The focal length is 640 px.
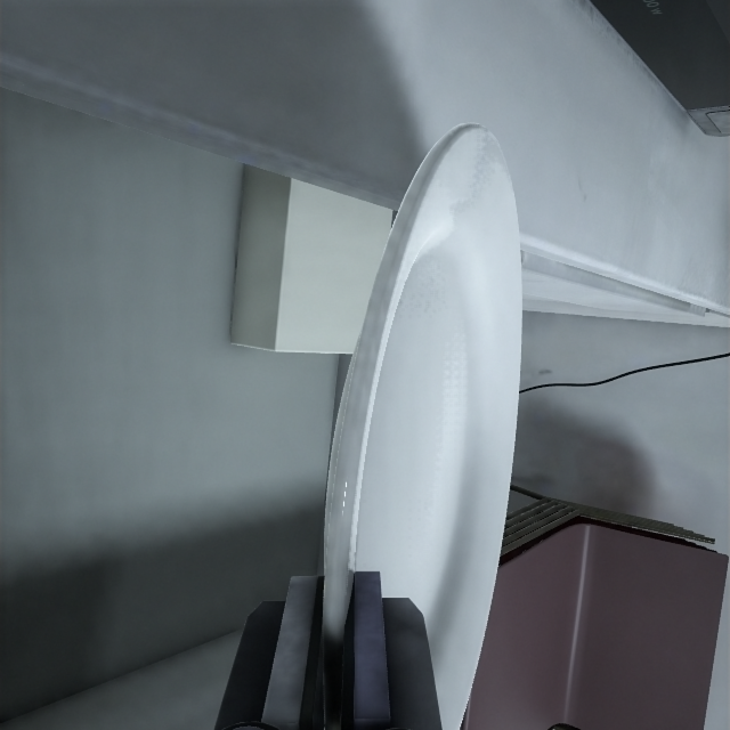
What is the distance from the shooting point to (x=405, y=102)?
0.862 ft

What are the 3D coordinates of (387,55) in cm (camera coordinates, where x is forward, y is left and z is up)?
(25.0, -0.9, 12.1)

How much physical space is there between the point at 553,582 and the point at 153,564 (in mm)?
1160

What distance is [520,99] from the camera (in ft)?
1.09

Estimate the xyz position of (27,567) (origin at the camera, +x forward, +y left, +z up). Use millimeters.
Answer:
(367, 193, -116)

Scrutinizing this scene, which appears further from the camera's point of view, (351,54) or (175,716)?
(175,716)

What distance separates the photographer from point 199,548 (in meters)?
0.46

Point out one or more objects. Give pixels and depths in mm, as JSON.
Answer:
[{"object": "white plate", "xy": [403, 481], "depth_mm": 181}]

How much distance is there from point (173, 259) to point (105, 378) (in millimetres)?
87

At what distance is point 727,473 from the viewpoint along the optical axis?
4.934ft

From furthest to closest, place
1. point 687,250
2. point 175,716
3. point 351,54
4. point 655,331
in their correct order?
point 655,331
point 687,250
point 175,716
point 351,54

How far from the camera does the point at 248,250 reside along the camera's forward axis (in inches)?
17.37

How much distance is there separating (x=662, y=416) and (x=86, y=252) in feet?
5.04

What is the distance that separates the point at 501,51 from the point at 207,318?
246mm

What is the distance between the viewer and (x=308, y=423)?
1.729 ft

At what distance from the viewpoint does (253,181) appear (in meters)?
0.44

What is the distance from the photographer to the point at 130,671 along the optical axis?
428 mm

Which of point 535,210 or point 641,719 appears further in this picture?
point 641,719
